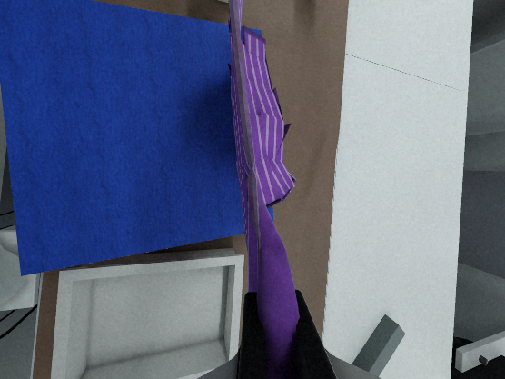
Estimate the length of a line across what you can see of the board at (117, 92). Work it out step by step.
True size ≈ 49.9 cm
Edge pixels: (108, 3), (135, 254)
Size in pixels = √((135 − 108)² + (254 − 3)²) = 252 px
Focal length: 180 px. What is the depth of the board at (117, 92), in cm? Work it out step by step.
Distance = focal length × true size ÷ size in pixels = 180 × 49.9 ÷ 252 = 35.6 cm
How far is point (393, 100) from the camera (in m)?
0.725
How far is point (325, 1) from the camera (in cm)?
61.8
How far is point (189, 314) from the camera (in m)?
0.483
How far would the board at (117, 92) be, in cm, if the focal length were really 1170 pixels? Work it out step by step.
Distance = focal length × true size ÷ size in pixels = 1170 × 49.9 ÷ 252 = 231.7 cm
